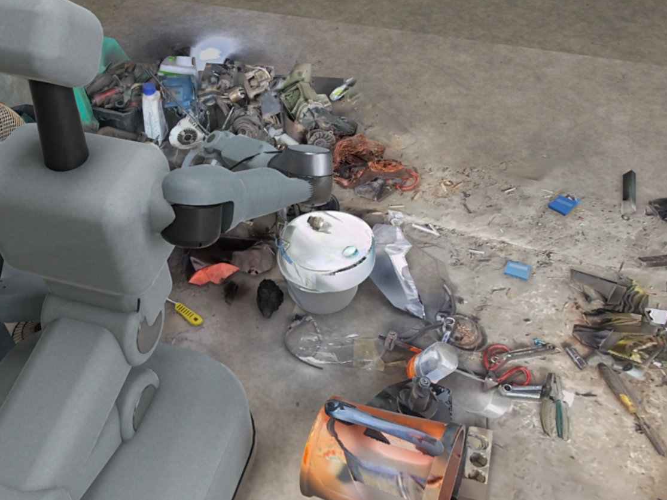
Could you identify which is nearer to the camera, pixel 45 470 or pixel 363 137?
pixel 45 470

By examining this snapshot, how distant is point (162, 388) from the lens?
4.957 ft

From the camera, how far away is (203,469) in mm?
1404

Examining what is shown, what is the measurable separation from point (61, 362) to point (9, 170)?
36.2 centimetres

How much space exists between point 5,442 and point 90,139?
536mm

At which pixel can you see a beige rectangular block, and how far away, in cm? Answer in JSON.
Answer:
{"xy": [476, 435], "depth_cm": 167.7}

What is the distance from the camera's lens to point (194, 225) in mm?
1164

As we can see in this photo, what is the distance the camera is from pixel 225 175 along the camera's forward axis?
3.940 ft

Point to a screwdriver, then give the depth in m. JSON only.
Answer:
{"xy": [609, 374], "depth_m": 1.825}

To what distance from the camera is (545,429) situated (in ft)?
5.69

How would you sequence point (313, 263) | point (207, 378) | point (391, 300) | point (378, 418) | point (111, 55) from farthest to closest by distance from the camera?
point (111, 55)
point (391, 300)
point (313, 263)
point (207, 378)
point (378, 418)

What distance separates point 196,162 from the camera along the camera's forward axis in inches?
92.89

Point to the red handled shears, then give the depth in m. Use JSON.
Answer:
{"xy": [490, 377], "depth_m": 1.831}

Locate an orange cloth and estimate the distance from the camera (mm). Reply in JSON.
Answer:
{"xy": [216, 272], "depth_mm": 2067}

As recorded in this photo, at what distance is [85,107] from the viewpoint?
2.34 meters

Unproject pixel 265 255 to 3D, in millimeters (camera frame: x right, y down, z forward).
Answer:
(-194, 15, 2085)

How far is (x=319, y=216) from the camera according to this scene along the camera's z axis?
1889mm

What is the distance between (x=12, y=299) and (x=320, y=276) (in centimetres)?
71.2

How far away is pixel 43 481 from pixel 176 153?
1382mm

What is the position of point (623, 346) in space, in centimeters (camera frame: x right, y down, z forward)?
(74.1, 24.7, 188.0)

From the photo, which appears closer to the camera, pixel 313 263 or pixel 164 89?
pixel 313 263

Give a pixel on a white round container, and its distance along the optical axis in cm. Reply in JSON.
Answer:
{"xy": [332, 248], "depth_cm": 184.0}

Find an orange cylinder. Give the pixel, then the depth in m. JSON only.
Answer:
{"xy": [362, 450], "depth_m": 1.426}
